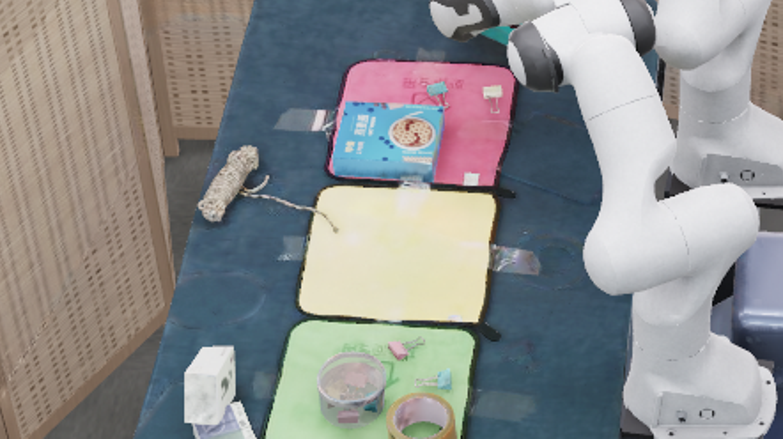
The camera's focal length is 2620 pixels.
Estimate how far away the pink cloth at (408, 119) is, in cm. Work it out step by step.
Real size ≈ 30.4 cm
Opposite edges: (333, 115), (513, 125)
Size in pixels = √((513 − 333)² + (125 − 115)²) = 180 px
Distance from the camera = focal length × real size / size in pixels = 2620 × 30.4 / 180 = 442.5 cm
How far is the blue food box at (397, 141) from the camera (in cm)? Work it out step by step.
Real size ≈ 17.1 cm
Opposite edges: (336, 137), (440, 144)
Size in pixels = √((440 − 336)² + (144 − 137)²) = 104 px
Distance from the camera = focal length × real size / size in pixels = 2620 × 17.1 / 104 = 430.8 cm
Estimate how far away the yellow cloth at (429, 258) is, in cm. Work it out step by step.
Real size ≈ 37.5 cm
Opposite edges: (306, 242), (538, 272)
Size in pixels = √((538 − 306)² + (272 − 242)²) = 234 px
Distance from the camera = focal length × real size / size in pixels = 2620 × 37.5 / 234 = 419.9 cm
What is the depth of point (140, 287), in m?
4.925
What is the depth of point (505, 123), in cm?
434.2
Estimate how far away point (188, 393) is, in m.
3.828
